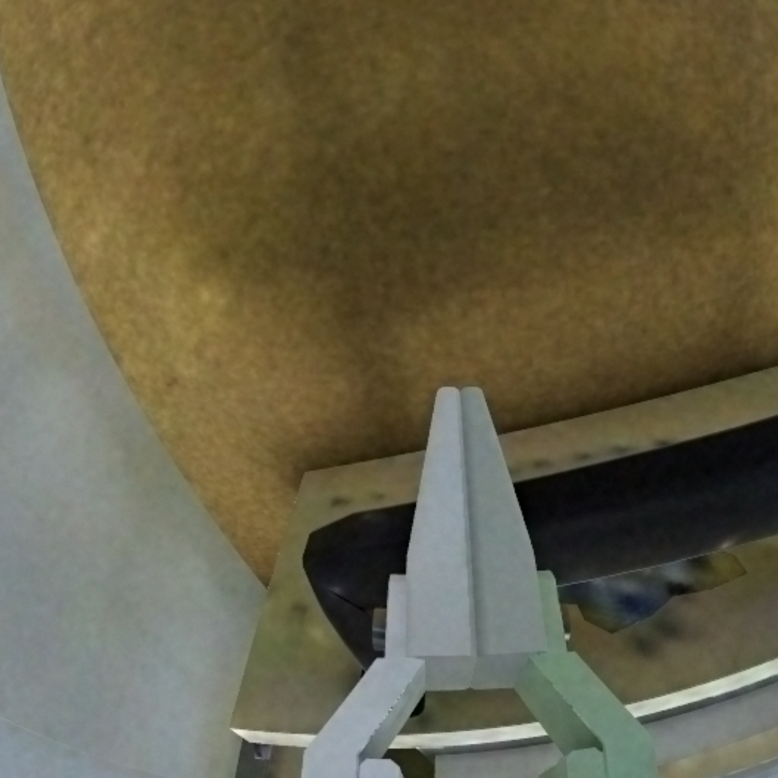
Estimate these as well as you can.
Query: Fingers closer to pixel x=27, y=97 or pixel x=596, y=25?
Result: pixel x=596, y=25
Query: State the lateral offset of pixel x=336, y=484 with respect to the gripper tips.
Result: left: 6.0 cm
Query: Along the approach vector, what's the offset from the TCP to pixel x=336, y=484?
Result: ~8.5 cm
